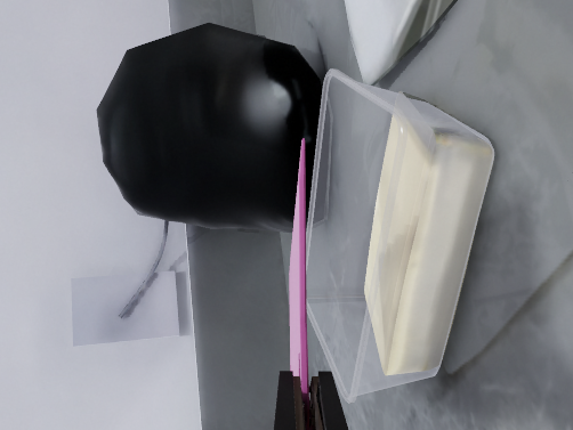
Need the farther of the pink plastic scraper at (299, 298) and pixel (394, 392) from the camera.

Pixel (394, 392).

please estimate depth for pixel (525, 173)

About 10 inches.

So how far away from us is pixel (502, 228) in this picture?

About 11 inches.

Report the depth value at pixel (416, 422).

About 15 inches.

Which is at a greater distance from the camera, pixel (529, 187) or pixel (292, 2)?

Pixel (292, 2).

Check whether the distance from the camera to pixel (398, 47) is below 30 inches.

Yes.

